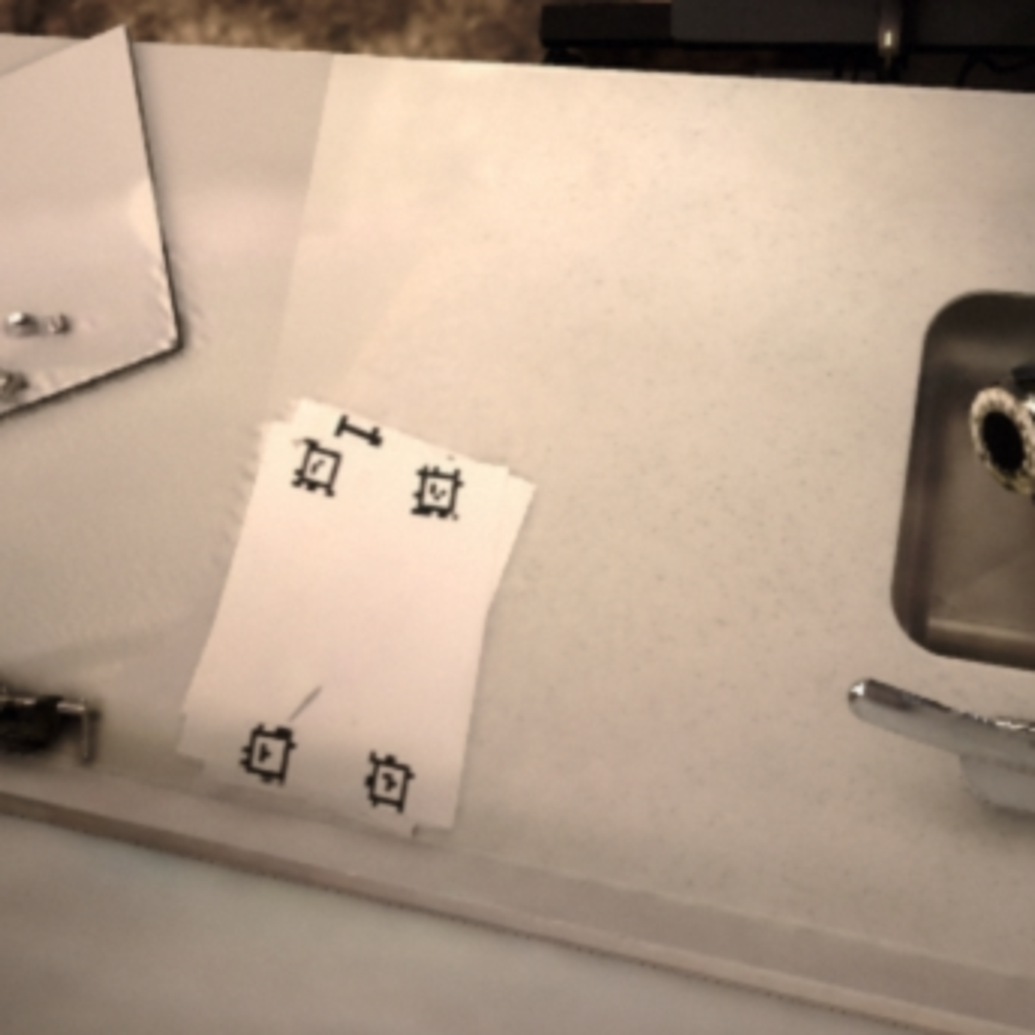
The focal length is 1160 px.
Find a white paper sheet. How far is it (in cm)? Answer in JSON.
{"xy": [392, 543], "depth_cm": 91.2}
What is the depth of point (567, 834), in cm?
85.5
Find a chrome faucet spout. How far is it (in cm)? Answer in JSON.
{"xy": [970, 741], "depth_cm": 68.5}
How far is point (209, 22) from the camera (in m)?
2.041
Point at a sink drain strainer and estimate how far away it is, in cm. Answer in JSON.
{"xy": [1018, 440], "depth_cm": 75.2}
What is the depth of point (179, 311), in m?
0.982
